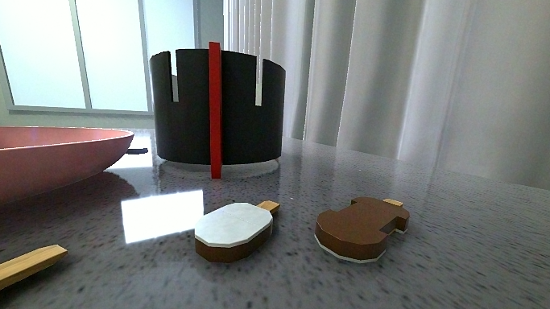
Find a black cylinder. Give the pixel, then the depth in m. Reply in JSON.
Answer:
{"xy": [233, 125], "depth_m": 0.172}

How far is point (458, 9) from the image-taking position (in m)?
0.255

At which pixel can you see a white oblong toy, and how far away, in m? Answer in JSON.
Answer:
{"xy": [246, 231], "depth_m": 0.069}

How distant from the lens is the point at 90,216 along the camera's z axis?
0.086 meters

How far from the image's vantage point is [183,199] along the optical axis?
4.39 inches

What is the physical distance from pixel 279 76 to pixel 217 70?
7.7 cm

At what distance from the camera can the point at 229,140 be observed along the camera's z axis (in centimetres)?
17.3

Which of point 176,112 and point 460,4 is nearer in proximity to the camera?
point 176,112

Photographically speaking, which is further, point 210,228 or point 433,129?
point 433,129

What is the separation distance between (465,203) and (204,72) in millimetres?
217

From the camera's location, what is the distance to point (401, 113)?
1.167ft

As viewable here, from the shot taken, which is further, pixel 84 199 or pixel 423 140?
pixel 423 140

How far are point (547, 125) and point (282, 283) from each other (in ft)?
1.043

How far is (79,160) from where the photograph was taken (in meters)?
0.097

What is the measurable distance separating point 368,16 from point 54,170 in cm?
49.2

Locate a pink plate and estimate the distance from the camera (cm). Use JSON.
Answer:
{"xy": [18, 161], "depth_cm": 7.3}

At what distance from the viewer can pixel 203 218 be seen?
0.076 metres

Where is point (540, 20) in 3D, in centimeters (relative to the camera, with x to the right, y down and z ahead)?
(25.3, -12.8, 20.6)

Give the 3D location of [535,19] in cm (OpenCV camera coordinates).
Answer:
(25.0, -13.0, 20.8)

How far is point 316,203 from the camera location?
0.120 meters
